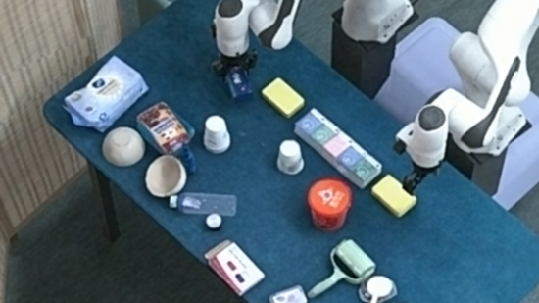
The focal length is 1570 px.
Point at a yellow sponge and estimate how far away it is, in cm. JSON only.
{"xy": [285, 100], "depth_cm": 456.6}
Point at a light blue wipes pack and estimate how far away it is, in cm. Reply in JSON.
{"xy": [104, 110], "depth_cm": 446.6}
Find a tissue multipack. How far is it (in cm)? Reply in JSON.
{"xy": [354, 169], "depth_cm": 444.6}
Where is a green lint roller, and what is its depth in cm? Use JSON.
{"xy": [348, 249], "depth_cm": 431.8}
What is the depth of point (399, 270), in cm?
435.2
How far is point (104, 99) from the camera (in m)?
4.468
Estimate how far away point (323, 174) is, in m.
4.487
